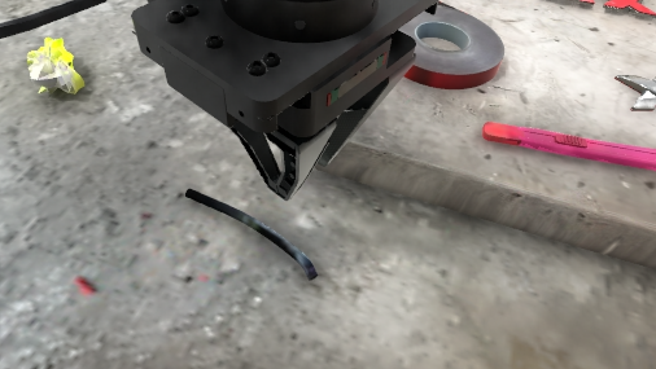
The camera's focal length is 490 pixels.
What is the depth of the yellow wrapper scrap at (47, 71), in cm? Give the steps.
Actual span: about 3.2 cm
Edge pixels: (31, 78), (72, 61)
Span in the image = sqrt((72 - 31)^2 + (78 - 61)^2) = 44 px
Depth = focal length * actual span / span in the image = 490 * 3.2 / 44 = 35.6 cm
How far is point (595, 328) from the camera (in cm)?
27.3
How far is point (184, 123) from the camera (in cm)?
36.1
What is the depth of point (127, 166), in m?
0.331
